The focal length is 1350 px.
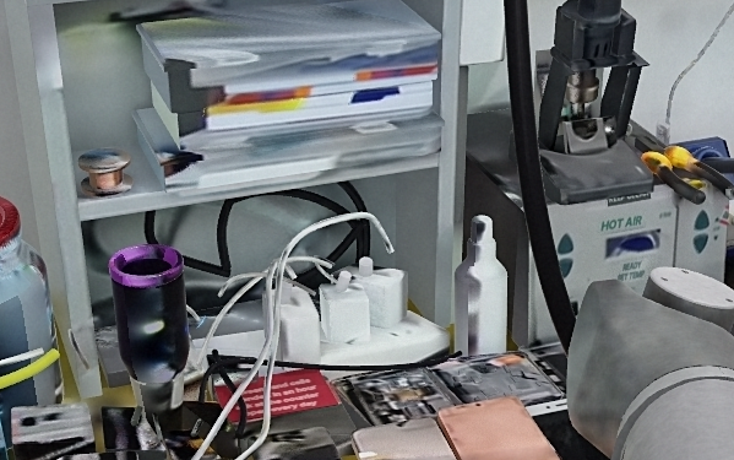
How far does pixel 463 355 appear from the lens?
1.146 meters

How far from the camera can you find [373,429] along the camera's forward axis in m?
1.016

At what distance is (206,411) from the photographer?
41.41 inches

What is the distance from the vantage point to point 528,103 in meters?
0.905

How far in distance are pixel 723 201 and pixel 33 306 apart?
58.4cm

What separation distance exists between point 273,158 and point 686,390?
1.759 ft

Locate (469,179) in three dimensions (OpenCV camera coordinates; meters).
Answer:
(0.093, -0.045, 1.223)

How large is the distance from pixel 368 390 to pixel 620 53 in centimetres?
35.1

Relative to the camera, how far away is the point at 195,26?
42.98 inches

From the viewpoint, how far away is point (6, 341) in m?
1.013

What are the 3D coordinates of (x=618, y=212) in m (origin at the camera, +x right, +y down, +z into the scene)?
(0.213, -0.015, 1.135)

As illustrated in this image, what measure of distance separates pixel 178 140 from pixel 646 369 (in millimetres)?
498

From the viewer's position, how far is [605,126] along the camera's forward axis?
117.3 cm

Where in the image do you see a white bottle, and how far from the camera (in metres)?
(471, 298), 1.122 metres

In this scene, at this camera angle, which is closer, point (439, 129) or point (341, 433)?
point (341, 433)

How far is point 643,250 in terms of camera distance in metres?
1.153

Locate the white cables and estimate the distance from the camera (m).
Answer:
(287,249), 1.056 m
